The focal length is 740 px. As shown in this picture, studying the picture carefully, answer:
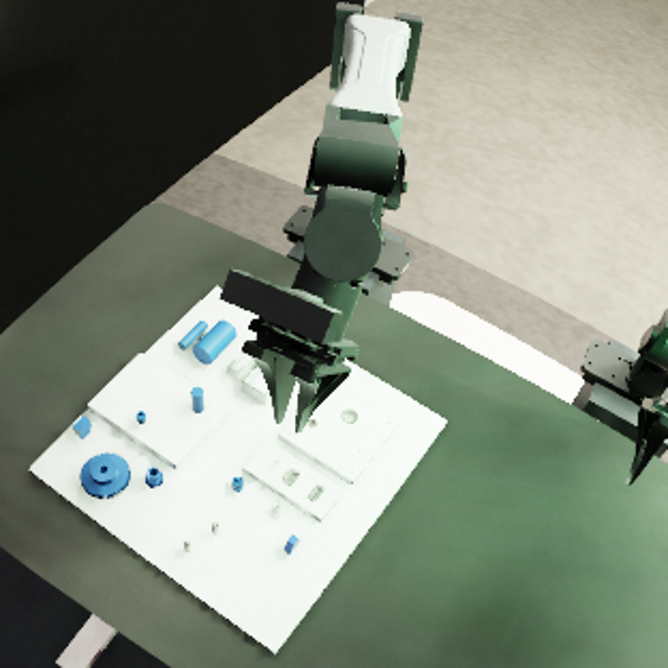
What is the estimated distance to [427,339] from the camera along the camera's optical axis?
106.2 centimetres

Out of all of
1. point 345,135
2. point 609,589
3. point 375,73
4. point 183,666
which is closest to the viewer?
point 345,135

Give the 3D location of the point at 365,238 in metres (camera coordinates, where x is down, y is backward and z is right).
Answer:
(-0.070, -0.546, 0.023)

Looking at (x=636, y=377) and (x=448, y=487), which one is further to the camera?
(x=636, y=377)

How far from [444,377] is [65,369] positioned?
0.520m

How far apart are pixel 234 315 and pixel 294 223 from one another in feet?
0.692

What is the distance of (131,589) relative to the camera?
77.6cm

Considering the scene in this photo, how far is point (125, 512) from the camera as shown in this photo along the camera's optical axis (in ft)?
2.724

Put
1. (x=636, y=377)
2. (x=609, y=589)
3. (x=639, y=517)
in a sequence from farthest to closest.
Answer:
1. (x=636, y=377)
2. (x=639, y=517)
3. (x=609, y=589)

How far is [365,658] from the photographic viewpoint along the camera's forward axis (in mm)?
757

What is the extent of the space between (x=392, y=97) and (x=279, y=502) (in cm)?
48.1

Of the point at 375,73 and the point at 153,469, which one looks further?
the point at 153,469

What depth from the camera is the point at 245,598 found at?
77.9cm

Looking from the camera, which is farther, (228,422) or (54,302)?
(54,302)

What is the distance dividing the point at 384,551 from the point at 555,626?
0.228 metres

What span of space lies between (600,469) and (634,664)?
26.9 centimetres

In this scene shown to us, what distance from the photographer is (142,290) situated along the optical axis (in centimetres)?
106.9

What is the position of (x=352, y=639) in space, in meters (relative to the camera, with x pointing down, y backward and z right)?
(0.335, -0.769, 0.024)

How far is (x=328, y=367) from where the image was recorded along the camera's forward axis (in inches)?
24.29

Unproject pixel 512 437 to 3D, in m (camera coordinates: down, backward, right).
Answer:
(0.132, -0.970, 0.241)

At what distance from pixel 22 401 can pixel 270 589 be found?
1.388ft

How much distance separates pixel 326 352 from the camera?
1.961 ft

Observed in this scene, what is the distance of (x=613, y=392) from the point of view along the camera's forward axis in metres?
1.047
